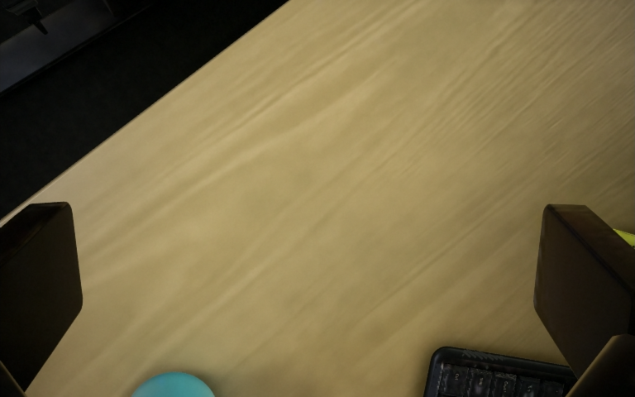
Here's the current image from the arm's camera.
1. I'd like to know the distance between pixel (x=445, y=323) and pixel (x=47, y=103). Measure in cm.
90.0 centimetres.
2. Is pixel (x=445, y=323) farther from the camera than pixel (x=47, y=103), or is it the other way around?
Pixel (x=47, y=103).
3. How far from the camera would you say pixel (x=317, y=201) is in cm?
48.6 centimetres.
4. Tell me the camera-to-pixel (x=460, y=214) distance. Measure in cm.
50.8 centimetres.
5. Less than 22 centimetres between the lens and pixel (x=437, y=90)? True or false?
False.
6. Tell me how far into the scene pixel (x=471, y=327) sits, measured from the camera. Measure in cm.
51.6 centimetres.
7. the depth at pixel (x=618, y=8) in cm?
52.3 centimetres.
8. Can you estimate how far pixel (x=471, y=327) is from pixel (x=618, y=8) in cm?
27.2 centimetres.
